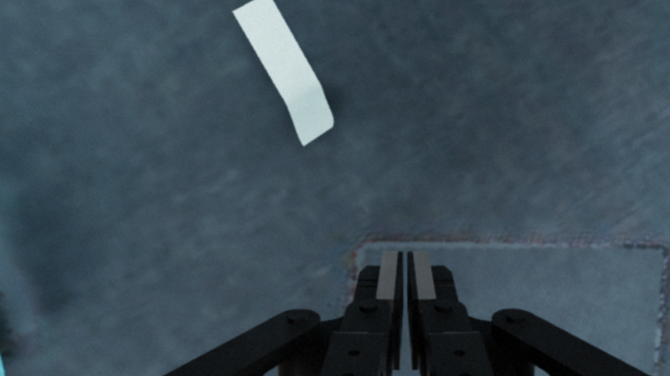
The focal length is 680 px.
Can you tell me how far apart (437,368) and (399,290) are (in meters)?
0.05

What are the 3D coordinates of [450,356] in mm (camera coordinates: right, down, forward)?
(25, 37, 148)

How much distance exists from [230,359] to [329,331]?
0.03 meters

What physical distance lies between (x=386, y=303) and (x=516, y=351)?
0.04 meters

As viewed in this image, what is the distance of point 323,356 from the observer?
0.18 meters

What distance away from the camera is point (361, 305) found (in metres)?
0.18

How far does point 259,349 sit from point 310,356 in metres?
0.02

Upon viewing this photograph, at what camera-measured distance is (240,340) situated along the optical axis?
16.9cm

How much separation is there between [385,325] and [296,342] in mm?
23

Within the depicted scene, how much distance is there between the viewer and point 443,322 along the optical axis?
6.78 inches

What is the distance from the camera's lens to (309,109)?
0.31m

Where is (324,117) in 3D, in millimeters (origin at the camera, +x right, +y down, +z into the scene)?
(-5, -31, 302)

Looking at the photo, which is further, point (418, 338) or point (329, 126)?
point (329, 126)

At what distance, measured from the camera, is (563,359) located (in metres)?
0.15

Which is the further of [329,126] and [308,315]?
[329,126]

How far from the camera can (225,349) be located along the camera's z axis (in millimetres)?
165

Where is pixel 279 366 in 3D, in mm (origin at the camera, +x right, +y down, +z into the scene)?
(-14, 46, 179)

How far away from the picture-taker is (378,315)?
0.18 metres

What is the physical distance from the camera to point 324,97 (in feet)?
1.01

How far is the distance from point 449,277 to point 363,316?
0.138 ft
